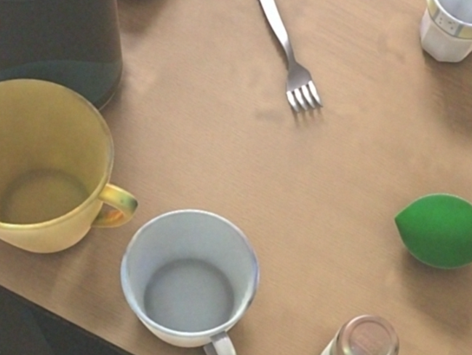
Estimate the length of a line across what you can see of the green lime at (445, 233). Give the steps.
Physical size ≈ 7.2 cm
Edge pixels: (426, 195), (461, 266)
Size in the image = √((461 - 426)² + (266 - 195)²) = 79 px
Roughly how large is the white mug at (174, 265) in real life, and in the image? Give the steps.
Physical size ≈ 10.6 cm
Edge pixels: (132, 238), (245, 313)
Size in the image = √((245 - 132)² + (313 - 238)²) = 136 px
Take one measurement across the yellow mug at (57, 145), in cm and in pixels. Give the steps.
Physical size ≈ 13.5 cm
Edge pixels: (57, 84), (57, 251)
Size in the image = 251 - 84 = 167 px
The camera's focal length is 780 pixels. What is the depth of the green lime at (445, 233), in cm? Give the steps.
Depth = focal length · physical size / size in the image = 780 · 7.2 / 79 = 71.1 cm
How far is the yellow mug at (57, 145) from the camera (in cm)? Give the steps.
Depth = focal length · physical size / size in the image = 780 · 13.5 / 167 = 63.1 cm
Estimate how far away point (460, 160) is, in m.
0.799
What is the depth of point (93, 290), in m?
0.676
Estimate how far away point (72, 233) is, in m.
0.621
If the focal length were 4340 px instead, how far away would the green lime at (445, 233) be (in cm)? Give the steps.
Depth = focal length · physical size / size in the image = 4340 · 7.2 / 79 = 395.5 cm
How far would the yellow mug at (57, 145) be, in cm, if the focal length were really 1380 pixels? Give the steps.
Depth = focal length · physical size / size in the image = 1380 · 13.5 / 167 = 111.6 cm
